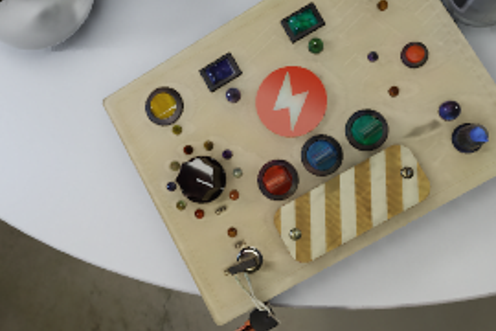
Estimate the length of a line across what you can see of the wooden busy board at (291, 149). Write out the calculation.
Actual size ≈ 19.4 cm
Edges: (165, 227), (466, 41)
Size in pixels = √((466 − 165)² + (227 − 41)²) = 354 px
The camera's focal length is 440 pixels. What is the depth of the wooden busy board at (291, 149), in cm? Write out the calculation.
Depth = focal length × actual size / size in pixels = 440 × 19.4 / 354 = 24.1 cm
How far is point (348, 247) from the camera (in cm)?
23.9
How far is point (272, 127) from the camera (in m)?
0.247
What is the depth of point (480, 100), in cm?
23.5
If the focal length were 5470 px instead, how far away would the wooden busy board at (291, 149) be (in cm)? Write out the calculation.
Depth = focal length × actual size / size in pixels = 5470 × 19.4 / 354 = 299.8 cm
